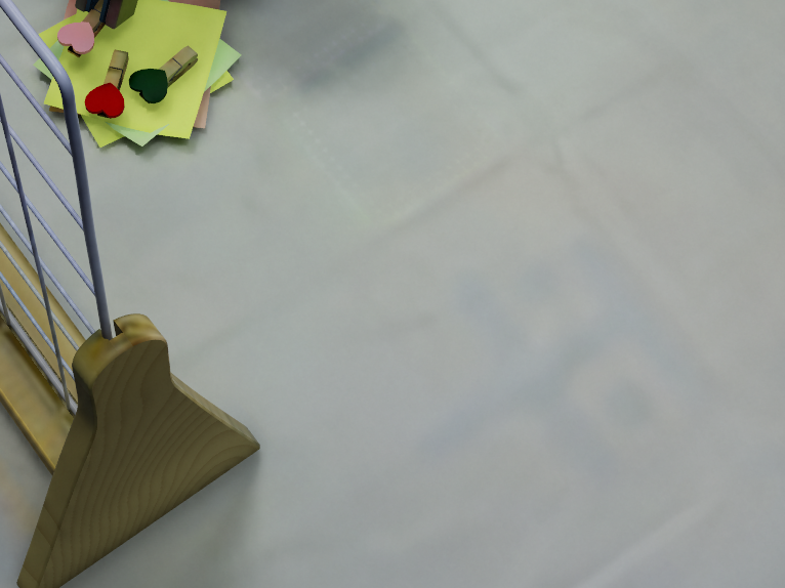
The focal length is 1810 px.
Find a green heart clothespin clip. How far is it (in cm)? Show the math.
Position in the image: (156, 78)
Edge pixels: (139, 96), (183, 47)
Size in pixels = √((183 - 139)² + (96 - 47)²) = 66 px
Real size ≈ 3.4 cm
Distance from the camera = focal length × real size / size in pixels = 1810 × 3.4 / 66 = 93.2 cm
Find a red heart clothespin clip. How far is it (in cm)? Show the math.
Position in the image: (112, 99)
Edge pixels: (101, 116), (118, 50)
Size in pixels = √((118 - 101)² + (116 - 50)²) = 68 px
Real size ≈ 3.6 cm
Distance from the camera = focal length × real size / size in pixels = 1810 × 3.6 / 68 = 95.8 cm
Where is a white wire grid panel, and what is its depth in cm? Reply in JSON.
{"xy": [23, 25], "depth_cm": 49.7}
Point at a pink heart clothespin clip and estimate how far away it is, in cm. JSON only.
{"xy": [80, 43], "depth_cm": 89.7}
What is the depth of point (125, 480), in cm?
75.4
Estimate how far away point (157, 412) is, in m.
0.713
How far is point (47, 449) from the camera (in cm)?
81.4
